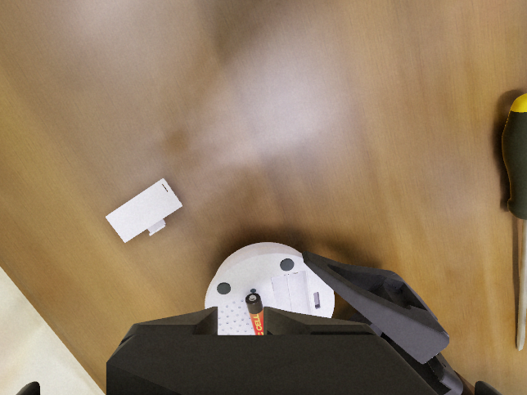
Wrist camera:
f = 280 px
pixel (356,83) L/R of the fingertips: right
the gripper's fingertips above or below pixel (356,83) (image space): below
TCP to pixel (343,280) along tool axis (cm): 1.8
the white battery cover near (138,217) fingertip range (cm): 10.5
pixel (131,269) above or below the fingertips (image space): above
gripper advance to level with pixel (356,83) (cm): 4.7
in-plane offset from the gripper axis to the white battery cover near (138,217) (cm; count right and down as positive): -7.2, -4.6
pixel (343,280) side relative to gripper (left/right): right
